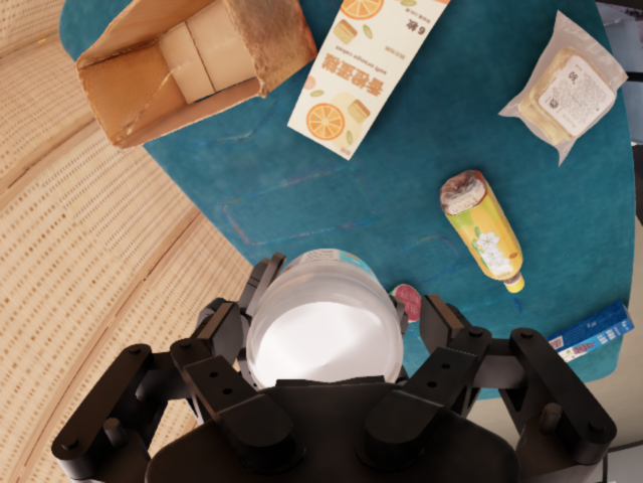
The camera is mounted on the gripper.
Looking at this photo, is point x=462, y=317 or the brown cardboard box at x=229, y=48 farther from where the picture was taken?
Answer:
Of the pair point x=462, y=317 and the brown cardboard box at x=229, y=48, the one farther out is the brown cardboard box at x=229, y=48.
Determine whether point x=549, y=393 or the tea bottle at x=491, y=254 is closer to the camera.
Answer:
Measured from the camera, the closer of point x=549, y=393 and the tea bottle at x=491, y=254 is point x=549, y=393.
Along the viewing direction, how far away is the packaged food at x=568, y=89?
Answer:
Seen from the camera, the packaged food at x=568, y=89 lies at a depth of 222 millimetres.
